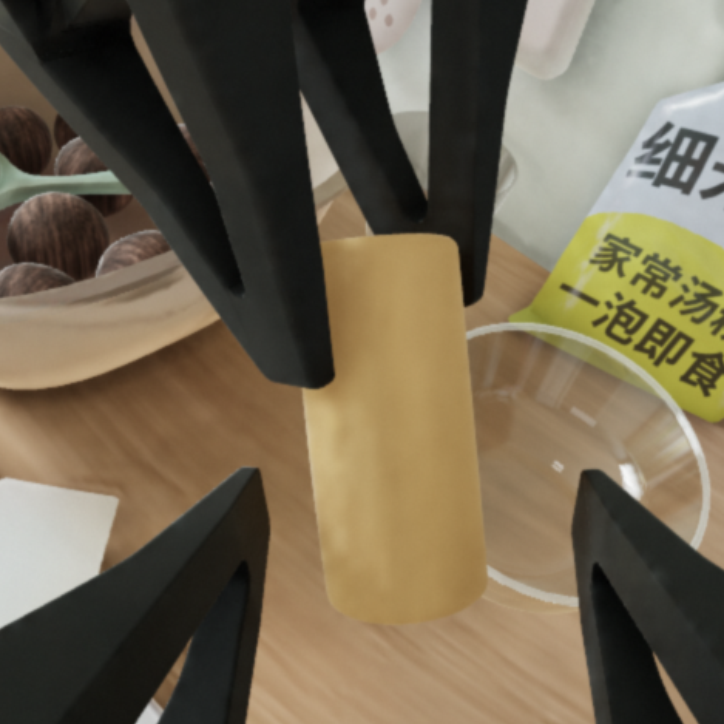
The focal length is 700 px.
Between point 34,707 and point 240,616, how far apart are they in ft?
0.164

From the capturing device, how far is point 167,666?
0.070 m

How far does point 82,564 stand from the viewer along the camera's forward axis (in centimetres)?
21.9

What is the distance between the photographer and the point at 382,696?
234 mm

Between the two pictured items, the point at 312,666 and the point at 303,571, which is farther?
the point at 303,571

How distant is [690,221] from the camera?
29.7cm

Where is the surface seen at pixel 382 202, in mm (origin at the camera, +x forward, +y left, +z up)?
(115, -3, 27)

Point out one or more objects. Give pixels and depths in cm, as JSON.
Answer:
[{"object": "yellow rounded block", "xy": [395, 428], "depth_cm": 9.3}, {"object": "noodle packet", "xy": [692, 286], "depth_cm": 30.9}]

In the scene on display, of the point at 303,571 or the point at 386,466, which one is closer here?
the point at 386,466

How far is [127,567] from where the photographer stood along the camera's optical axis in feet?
0.245

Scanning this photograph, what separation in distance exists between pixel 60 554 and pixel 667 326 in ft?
0.937

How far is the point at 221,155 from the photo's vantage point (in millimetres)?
74

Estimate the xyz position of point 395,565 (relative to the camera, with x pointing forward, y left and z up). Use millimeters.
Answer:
(94, -4, -28)

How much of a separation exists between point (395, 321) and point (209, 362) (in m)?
0.232

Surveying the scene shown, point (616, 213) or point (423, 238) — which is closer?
point (423, 238)

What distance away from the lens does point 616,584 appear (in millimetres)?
84

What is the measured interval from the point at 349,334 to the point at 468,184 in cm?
2.8

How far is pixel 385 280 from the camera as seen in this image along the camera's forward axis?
0.092 m
